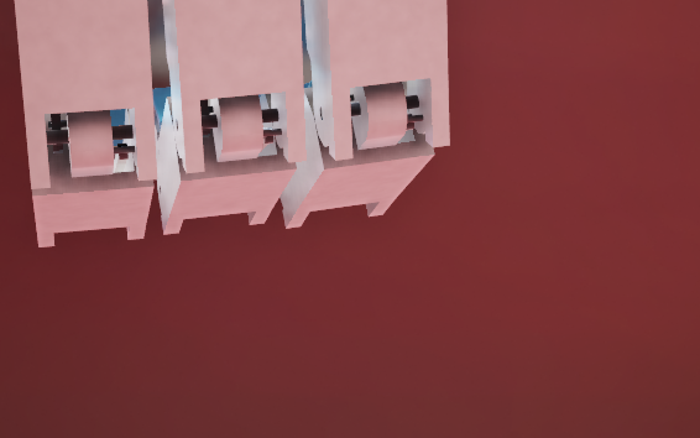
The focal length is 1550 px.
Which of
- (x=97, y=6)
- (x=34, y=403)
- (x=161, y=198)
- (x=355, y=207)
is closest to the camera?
(x=97, y=6)

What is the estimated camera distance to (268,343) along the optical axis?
19.25 inches

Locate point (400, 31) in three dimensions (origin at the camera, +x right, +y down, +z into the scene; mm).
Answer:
(11, -40, 330)

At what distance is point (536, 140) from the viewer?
447 mm

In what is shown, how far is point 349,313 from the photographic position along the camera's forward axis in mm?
483

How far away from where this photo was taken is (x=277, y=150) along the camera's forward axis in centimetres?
34.9

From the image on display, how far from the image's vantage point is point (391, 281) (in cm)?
47.6

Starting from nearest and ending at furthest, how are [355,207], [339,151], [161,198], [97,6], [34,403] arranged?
[97,6]
[339,151]
[161,198]
[355,207]
[34,403]

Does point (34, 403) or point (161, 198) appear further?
point (34, 403)

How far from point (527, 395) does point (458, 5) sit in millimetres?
152

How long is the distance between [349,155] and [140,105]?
1.85 inches

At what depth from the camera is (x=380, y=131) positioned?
0.342 m

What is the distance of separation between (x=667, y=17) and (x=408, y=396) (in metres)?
0.156

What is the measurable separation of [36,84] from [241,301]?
0.566 ft

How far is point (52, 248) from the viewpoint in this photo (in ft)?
1.507

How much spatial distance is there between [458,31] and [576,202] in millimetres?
72

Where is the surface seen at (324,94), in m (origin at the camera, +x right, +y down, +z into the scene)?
(-0.006, -0.027, 0.338)

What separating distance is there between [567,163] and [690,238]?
51 millimetres

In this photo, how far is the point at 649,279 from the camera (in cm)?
48.3

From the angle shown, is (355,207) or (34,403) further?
(34,403)

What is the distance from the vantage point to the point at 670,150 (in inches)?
17.81

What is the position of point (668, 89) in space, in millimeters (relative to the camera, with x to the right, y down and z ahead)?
(91, -37, 439)
